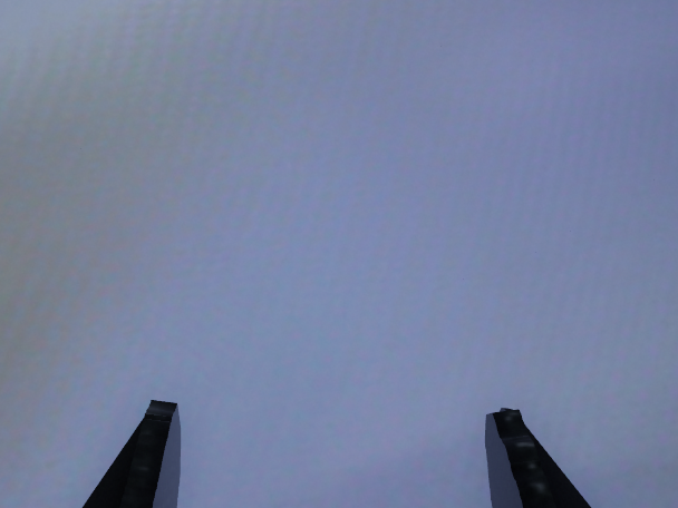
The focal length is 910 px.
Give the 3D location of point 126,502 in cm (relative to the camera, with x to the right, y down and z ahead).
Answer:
(-2.2, 2.5, 9.1)

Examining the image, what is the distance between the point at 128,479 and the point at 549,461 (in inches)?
1.85

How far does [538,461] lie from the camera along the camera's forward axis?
0.324 ft

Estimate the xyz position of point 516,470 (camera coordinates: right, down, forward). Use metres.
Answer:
(0.019, 0.023, 0.098)

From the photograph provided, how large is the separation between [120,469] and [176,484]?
0.010m

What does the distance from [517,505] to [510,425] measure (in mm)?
12

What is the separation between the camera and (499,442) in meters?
0.105

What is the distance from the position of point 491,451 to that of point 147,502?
41 mm

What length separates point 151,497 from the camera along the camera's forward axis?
9.3cm

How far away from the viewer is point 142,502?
0.302ft

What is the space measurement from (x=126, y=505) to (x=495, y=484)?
0.139 feet

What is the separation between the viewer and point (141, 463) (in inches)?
3.83

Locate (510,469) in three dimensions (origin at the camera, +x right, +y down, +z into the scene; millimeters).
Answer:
(18, 23, 99)

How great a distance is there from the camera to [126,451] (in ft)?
0.343

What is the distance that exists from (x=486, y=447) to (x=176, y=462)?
0.038 meters

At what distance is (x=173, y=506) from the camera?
0.107 m

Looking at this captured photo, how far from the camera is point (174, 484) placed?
0.108m

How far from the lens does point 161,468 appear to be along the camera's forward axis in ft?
0.320
